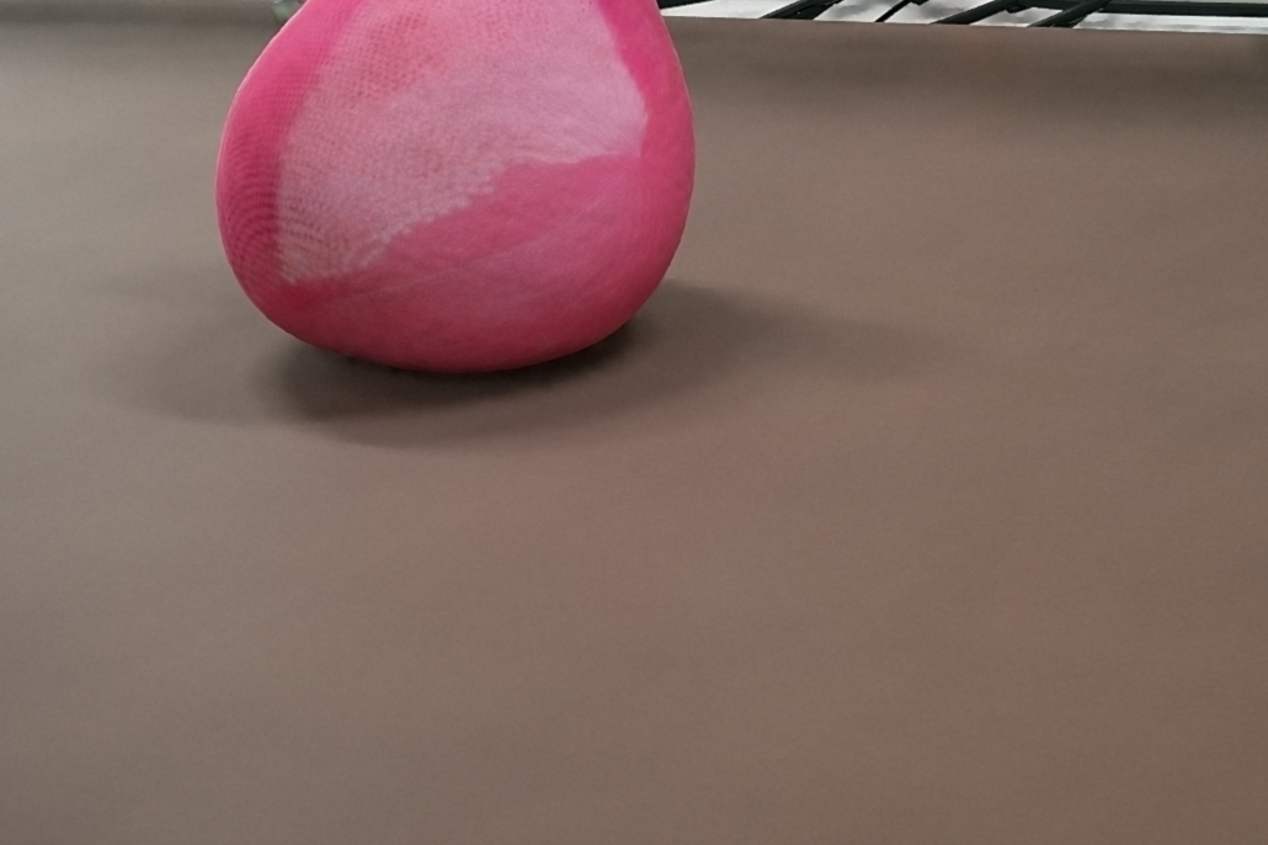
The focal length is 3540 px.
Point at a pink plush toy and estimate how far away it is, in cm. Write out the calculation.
Pixel: (414, 171)
Edges: (272, 40), (683, 72)
Apparent size = √((683 - 272)² + (72 - 40)²) = 412 px
True size ≈ 13.9 cm
Depth = focal length · true size / apparent size = 3540 · 13.9 / 412 = 119.4 cm
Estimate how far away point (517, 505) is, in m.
1.06
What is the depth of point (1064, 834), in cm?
78.9
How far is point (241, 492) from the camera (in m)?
1.12
